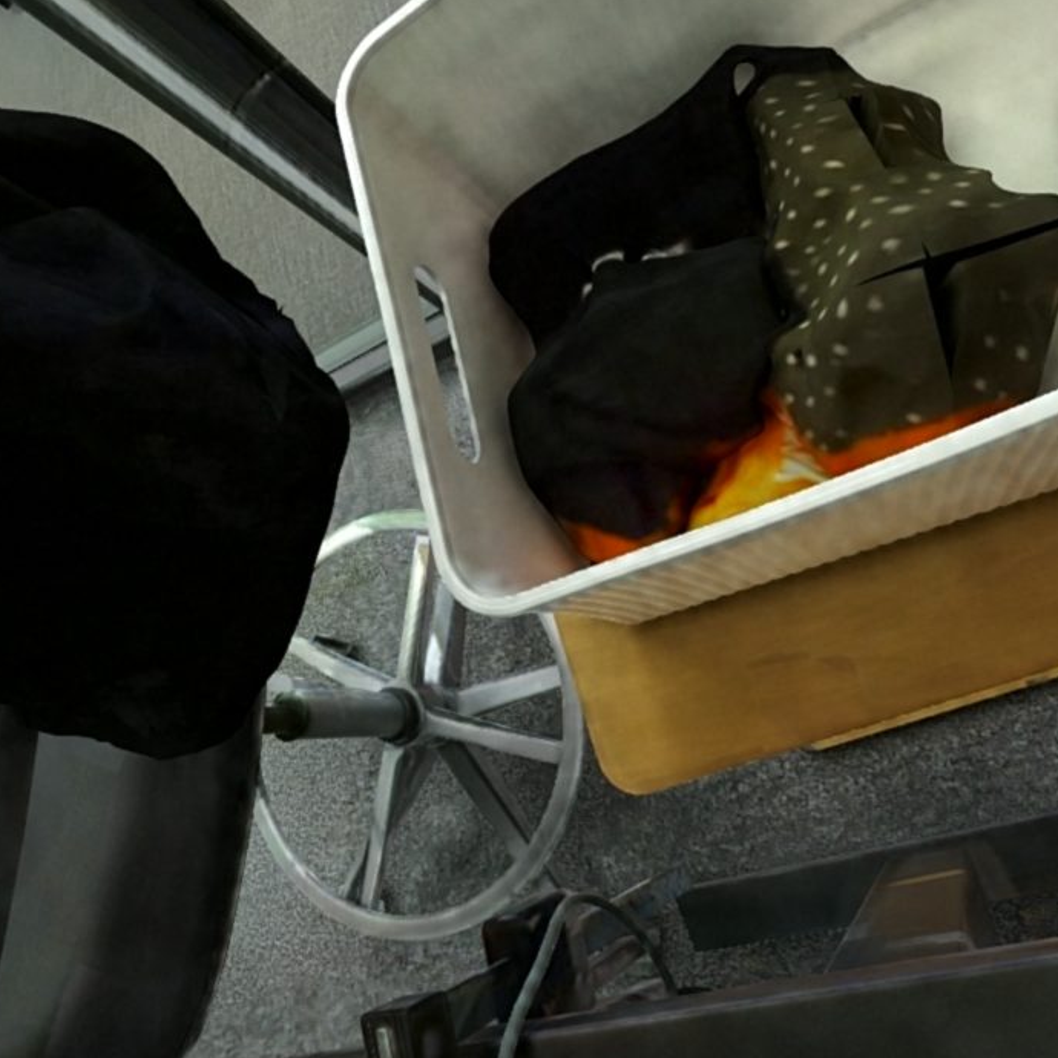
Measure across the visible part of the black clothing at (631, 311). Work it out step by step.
Physical size ≈ 24.1 cm
Opposite edges: (586, 559), (670, 104)
Apparent size = √((670 − 586)² + (559 − 104)²) = 463 px
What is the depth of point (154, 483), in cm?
31.9
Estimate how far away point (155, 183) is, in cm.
39.3
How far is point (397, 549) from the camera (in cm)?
138.7
